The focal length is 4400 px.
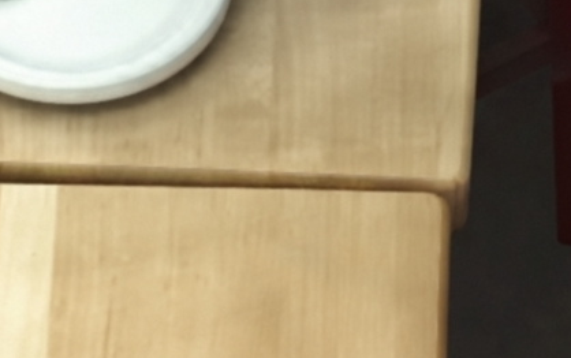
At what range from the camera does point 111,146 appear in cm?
205.4

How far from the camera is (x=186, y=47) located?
2058 mm

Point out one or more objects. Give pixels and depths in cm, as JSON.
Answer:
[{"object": "stool", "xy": [559, 43], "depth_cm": 300.6}]

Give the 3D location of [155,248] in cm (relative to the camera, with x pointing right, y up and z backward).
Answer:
(-6.0, -3.2, -201.8)

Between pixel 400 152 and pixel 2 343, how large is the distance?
0.21m

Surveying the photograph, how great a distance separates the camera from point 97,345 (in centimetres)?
198.5

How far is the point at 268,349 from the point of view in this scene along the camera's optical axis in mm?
1984

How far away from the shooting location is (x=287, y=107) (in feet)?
6.79

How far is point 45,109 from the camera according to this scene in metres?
2.07

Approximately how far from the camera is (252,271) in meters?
2.01

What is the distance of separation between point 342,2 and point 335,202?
0.12 m

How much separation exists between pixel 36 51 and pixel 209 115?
8.8cm

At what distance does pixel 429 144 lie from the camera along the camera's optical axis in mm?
2055

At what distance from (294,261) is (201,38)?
12.3 centimetres

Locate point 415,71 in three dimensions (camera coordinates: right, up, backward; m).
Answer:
(0.062, 0.051, -2.082)
